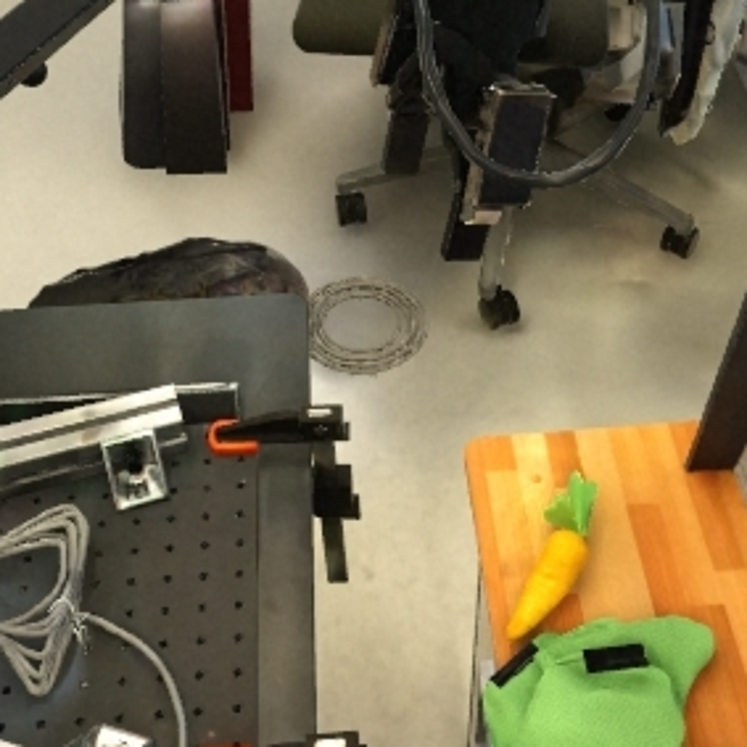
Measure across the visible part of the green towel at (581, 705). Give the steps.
Physical size ≈ 15.8 cm
Edge pixels: (483, 709), (686, 701)
Apparent size = √((686 − 483)² + (709 − 701)²) = 203 px
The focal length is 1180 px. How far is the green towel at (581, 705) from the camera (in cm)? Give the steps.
Depth = focal length × physical size / apparent size = 1180 × 15.8 / 203 = 91.8 cm
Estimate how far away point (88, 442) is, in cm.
87.6
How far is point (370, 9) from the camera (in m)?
1.707
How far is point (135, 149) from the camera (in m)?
2.286
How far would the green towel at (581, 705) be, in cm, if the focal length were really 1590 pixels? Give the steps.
Depth = focal length × physical size / apparent size = 1590 × 15.8 / 203 = 123.8 cm
